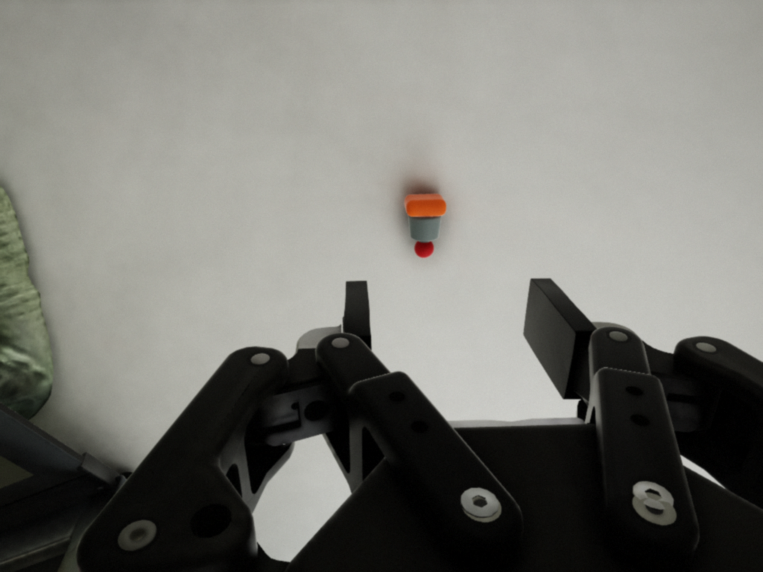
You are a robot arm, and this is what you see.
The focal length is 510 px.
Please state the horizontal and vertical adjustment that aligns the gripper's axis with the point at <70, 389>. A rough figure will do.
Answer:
8 inches to the left / 4 inches down
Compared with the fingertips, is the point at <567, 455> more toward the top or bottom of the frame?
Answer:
bottom
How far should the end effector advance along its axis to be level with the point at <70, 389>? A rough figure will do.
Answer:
4 inches
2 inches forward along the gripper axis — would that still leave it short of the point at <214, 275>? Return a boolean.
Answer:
true
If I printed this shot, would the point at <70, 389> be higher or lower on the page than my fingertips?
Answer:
lower
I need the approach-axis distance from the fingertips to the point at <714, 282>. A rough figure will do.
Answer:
4 inches
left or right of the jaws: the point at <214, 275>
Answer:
left
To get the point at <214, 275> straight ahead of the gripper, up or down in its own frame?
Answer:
down
